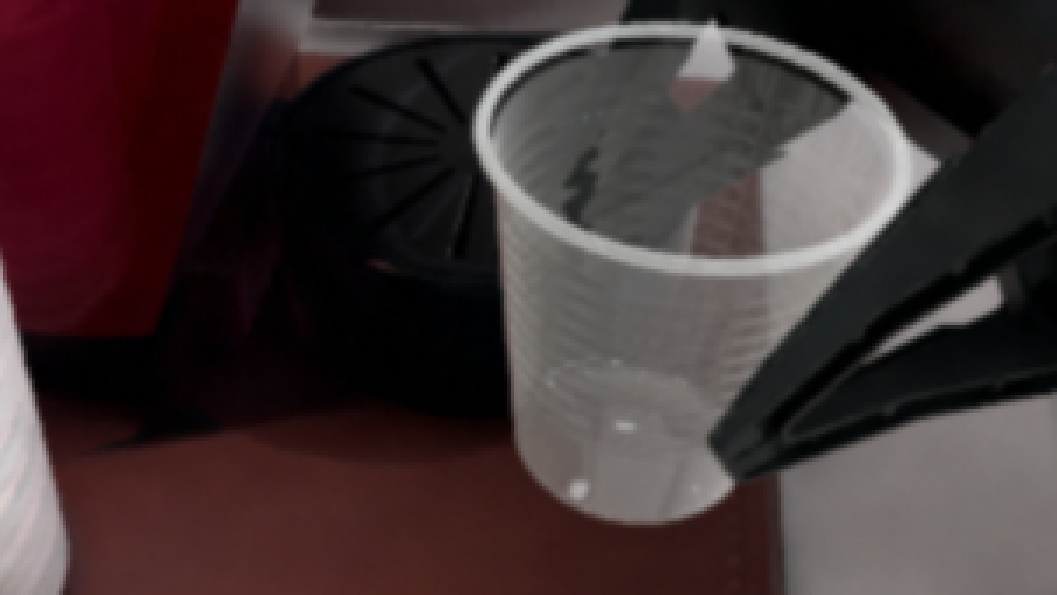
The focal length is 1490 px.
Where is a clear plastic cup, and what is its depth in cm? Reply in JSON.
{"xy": [614, 348], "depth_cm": 24.1}
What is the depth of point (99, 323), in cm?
33.3
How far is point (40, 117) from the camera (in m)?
0.29
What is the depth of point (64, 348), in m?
0.34
